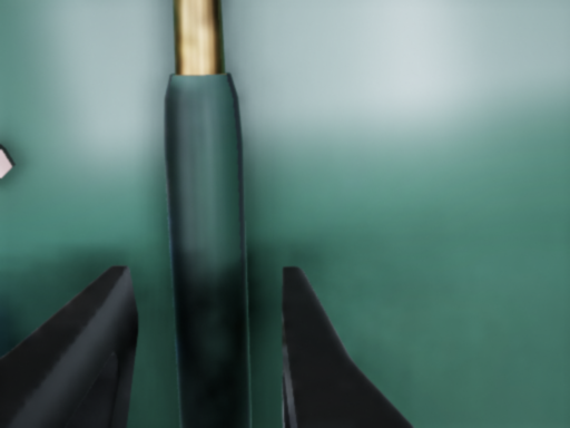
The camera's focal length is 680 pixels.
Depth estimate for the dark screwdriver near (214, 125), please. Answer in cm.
11.2 centimeters
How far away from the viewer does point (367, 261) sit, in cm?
13.4 centimeters
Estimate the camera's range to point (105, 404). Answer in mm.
105 millimeters
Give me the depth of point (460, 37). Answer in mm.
124 millimeters
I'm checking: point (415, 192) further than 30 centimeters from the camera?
nope
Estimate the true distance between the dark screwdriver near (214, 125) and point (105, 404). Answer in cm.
4.7 centimeters
